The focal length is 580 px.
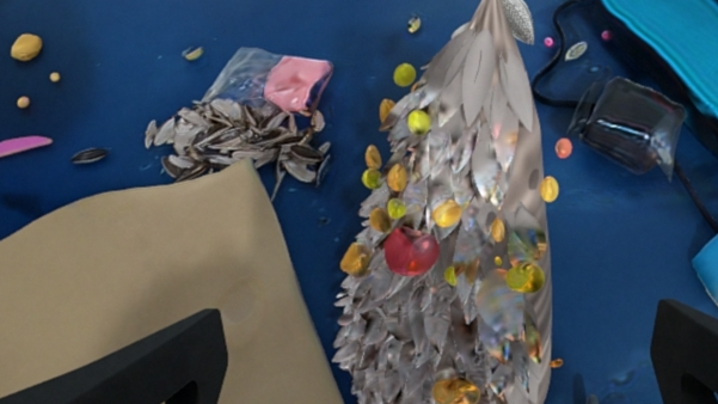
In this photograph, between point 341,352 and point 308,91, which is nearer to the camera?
point 341,352

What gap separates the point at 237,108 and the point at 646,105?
0.258m

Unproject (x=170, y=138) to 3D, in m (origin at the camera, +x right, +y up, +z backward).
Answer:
(-0.119, 0.042, -0.393)

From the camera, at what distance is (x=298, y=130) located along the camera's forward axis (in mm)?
384

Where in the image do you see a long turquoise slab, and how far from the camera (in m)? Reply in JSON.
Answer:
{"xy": [710, 91], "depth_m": 0.335}

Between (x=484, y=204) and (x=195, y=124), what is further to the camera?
(x=195, y=124)

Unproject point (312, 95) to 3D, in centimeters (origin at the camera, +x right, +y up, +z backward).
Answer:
(-2.8, 6.9, -37.4)

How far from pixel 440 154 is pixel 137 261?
23.5 cm

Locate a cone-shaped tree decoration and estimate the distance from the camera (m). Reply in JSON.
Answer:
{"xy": [439, 248], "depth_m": 0.178}

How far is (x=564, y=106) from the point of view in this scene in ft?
1.206

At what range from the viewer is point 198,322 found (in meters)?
0.114

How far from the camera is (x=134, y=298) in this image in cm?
32.8

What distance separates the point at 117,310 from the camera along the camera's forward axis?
12.82 inches

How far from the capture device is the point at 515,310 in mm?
186

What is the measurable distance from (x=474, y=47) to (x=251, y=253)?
22.0cm

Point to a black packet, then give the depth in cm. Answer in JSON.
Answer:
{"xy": [633, 110], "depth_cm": 32.6}

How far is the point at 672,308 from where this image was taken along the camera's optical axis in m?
0.102

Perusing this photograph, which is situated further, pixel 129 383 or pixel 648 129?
pixel 648 129

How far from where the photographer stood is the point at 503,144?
15.3cm

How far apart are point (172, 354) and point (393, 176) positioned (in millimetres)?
80
